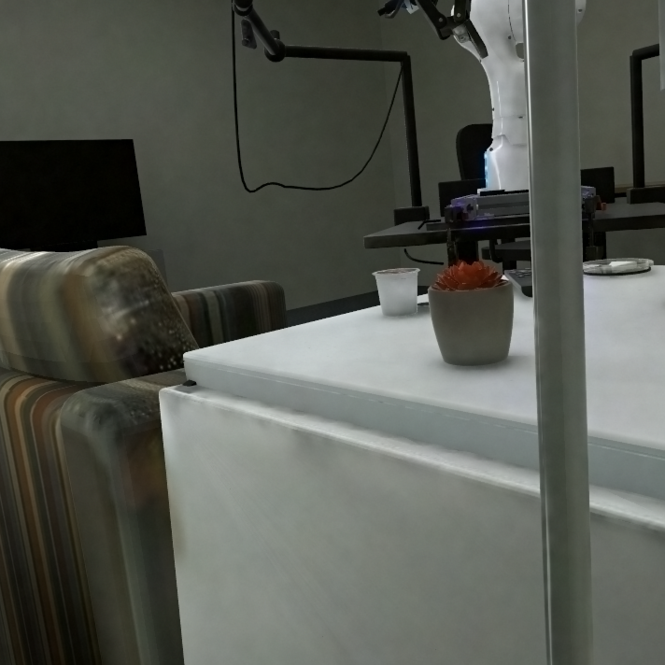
Input: Say the depth of the surface at (208, 466).
Output: 59.0 centimetres
Input: how far is the succulent seen at (488, 302) from the coffee pod seen at (393, 280) in real life
Output: 24.0 centimetres
Input: I'd like the distance from the camera to the surface at (536, 643).
Output: 36.1 centimetres
Input: Distance, the surface at (388, 609) to the surface at (114, 393)?
Output: 37.6 centimetres
Input: Guess how far the coffee pod seen at (393, 280) is from the lens.
Output: 71.3 centimetres
